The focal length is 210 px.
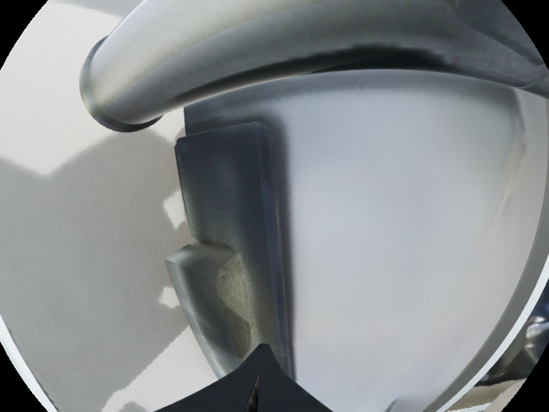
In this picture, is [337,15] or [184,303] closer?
[337,15]

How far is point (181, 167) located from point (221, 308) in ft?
0.195

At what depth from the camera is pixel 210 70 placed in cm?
3.4

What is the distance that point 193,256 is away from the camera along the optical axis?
0.263 ft

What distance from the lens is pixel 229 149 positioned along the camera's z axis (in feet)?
0.231

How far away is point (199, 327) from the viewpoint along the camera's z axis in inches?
3.38

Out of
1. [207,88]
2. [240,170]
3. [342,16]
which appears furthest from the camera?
[240,170]

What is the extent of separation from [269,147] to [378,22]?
0.169 feet

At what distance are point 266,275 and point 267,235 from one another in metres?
0.018

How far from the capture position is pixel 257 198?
2.81 inches

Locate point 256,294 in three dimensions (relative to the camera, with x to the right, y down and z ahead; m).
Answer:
(-0.008, 0.038, 0.086)

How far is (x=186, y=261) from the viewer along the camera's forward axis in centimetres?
7.6

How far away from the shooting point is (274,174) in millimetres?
71

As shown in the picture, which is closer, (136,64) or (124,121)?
(136,64)

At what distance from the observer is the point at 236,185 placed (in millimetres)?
73

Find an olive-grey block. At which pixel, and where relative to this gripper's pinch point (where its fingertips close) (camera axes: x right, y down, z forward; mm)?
[214,305], offset (-19, -30, -8)

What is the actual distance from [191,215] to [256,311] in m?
0.053

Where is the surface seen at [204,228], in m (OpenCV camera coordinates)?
(-0.030, 0.010, 0.086)
